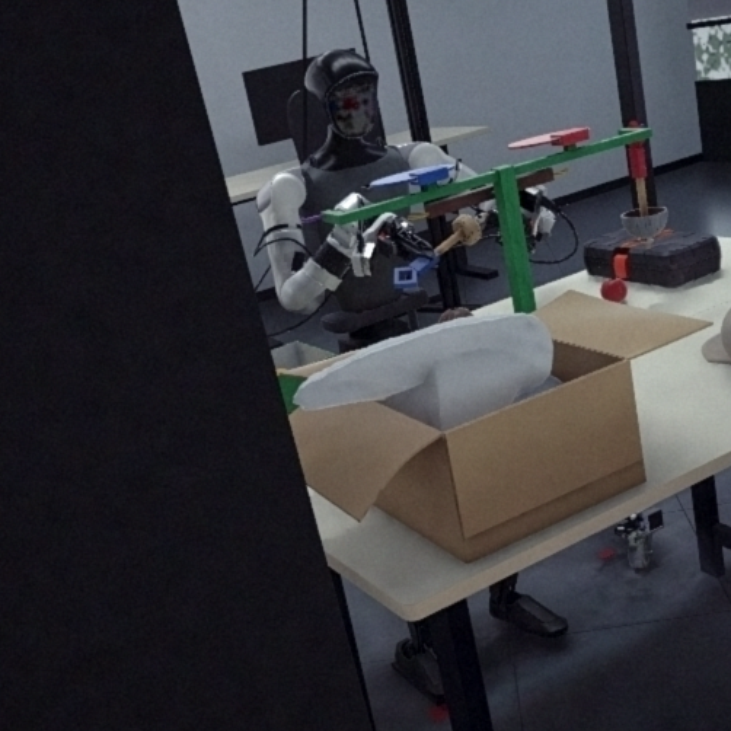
camera to the brown cardboard box at pixel [439, 495] distance pls
(in cm) Tell me briefly.
The brown cardboard box at pixel [439, 495] appears at a camera distance of 112 centimeters.

camera to pixel [101, 708] distance pls
(in cm) Tell me briefly.
Pixel [101, 708] appears at a camera distance of 90 centimeters.

camera to pixel [698, 688] distance pls
(in cm) Tell me briefly.
Pixel [698, 688] appears at a camera distance of 206 centimeters.

camera to pixel [366, 623] distance pls
(in cm) Tell me briefly.
Pixel [366, 623] appears at a camera distance of 252 centimeters.

camera to the blue rod at pixel [412, 270] distance pls
(in cm) Tell me briefly.
The blue rod at pixel [412, 270] appears at a camera distance of 172 centimeters.

camera to the stand at pixel [523, 283] distance pls
(in cm) Tell me briefly.
The stand at pixel [523, 283] appears at a camera distance of 165 centimeters.

